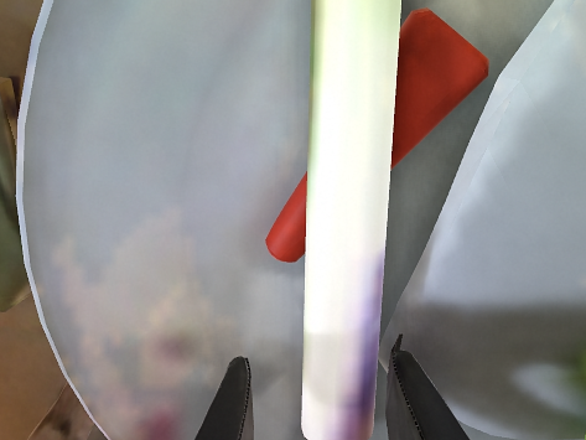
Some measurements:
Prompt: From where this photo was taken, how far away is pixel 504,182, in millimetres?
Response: 85

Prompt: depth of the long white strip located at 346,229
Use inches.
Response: 3.6

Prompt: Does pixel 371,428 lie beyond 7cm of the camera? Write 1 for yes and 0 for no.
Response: 1

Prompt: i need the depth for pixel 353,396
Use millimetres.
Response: 117

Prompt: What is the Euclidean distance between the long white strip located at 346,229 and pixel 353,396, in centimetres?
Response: 4.6

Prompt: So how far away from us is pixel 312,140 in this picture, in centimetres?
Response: 8.6

